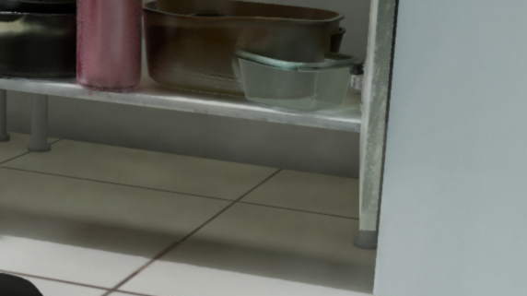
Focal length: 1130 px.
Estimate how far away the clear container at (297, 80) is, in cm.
151.7
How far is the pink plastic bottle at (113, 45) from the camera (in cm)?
153.0
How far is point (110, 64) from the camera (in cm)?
153.5
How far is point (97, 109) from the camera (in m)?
2.217
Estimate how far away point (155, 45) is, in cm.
157.2
